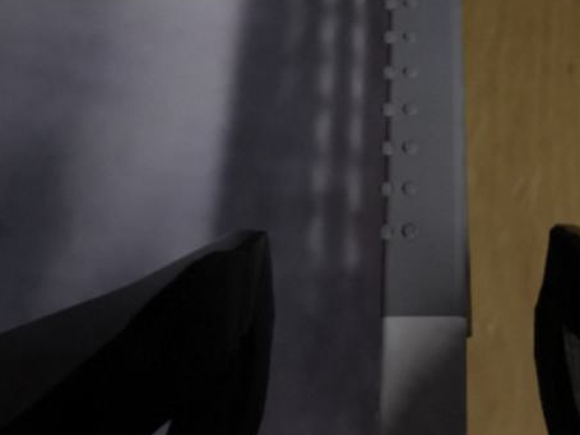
**which is deeper pixel (435,214) or pixel (527,260)
[1] pixel (435,214)
[2] pixel (527,260)**
2

**I'm trying to figure out if pixel (205,425) or pixel (259,70) is closer to the camera. Which?
[1] pixel (205,425)
[2] pixel (259,70)**
1

**Which is further off, pixel (460,337) or pixel (241,216)?
[1] pixel (241,216)
[2] pixel (460,337)**
1

**how far between pixel (527,260) and pixel (305,175)
[1] 13.7cm
[2] 6.3cm
[3] 29.5cm
[4] 2.9cm**
2

**how far away is pixel (305,175) from the camera in this shot
[1] 31.5cm
[2] 11.9cm
[3] 51.4cm
[4] 19.3cm**
4

